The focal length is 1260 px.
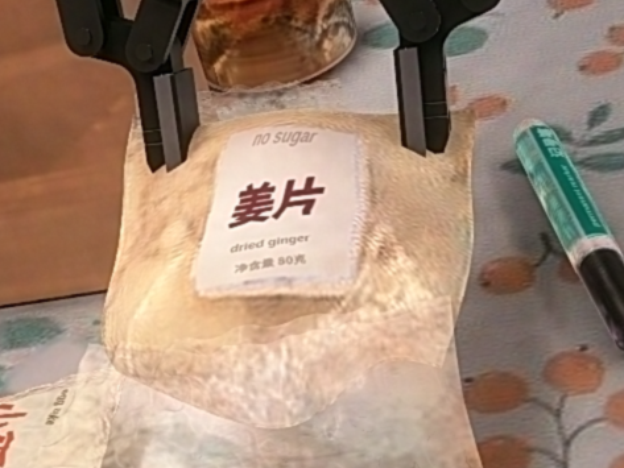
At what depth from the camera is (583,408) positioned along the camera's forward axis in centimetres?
39.4

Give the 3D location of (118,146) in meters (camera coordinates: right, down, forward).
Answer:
(-0.073, -0.032, 0.472)

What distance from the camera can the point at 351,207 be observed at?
337 millimetres

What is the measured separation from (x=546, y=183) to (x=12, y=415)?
0.21 m

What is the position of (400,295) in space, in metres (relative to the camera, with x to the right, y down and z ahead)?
(0.022, 0.016, 0.321)

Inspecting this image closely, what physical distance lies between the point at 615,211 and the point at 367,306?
0.19m

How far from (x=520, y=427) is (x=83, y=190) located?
0.19 metres

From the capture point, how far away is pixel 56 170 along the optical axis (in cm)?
47.8

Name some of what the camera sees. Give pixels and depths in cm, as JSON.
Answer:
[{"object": "clear snack bag", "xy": [249, 243], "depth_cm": 32.9}]

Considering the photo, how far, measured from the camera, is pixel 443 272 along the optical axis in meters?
0.33

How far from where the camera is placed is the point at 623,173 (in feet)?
1.64

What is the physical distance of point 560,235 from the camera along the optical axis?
45.5 cm

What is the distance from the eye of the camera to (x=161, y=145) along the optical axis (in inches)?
15.10

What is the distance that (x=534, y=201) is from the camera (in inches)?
19.52
